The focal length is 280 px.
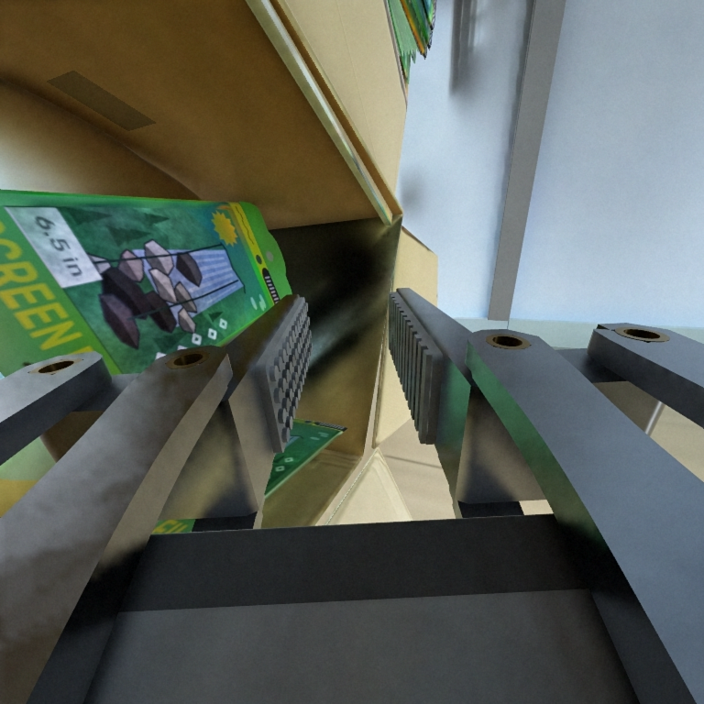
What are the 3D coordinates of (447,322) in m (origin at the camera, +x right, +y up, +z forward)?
(0.022, 0.007, 0.065)

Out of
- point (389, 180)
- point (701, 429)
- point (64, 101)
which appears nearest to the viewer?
point (64, 101)

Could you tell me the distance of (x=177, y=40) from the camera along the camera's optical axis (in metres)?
0.10

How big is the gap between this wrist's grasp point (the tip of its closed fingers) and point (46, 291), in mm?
115

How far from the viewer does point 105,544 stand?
0.058ft

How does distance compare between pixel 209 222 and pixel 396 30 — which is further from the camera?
pixel 396 30

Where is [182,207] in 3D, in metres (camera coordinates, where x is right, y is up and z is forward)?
(-0.106, 0.091, 0.178)

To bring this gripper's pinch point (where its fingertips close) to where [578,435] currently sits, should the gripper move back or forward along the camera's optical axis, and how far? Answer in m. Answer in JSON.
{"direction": "back", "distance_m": 0.079}

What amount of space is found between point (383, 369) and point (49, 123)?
27.0cm

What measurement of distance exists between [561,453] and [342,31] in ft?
0.65

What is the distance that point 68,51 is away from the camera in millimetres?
110

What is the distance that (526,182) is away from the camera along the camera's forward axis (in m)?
0.80

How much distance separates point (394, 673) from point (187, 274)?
0.644 feet

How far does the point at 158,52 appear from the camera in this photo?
0.11m

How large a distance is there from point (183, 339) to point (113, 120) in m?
0.12

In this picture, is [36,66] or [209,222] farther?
[209,222]

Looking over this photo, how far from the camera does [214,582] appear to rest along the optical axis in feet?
0.07

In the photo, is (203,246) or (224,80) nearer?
(224,80)

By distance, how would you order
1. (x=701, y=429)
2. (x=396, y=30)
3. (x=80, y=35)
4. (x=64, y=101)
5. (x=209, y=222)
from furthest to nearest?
(x=701, y=429)
(x=396, y=30)
(x=209, y=222)
(x=64, y=101)
(x=80, y=35)

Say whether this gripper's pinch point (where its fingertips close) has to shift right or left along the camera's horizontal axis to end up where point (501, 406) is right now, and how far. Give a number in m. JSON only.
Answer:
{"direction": "right", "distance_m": 0.018}

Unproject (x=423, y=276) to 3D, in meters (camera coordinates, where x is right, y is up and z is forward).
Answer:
(0.082, 0.087, 0.326)

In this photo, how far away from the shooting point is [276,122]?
14.7 cm

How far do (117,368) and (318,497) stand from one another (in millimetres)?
173

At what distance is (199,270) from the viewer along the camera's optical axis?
18.0 centimetres

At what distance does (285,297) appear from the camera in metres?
0.10

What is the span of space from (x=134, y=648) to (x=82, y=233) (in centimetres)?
16.3

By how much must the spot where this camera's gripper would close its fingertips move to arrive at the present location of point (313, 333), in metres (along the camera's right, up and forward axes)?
(-0.042, 0.011, 0.208)
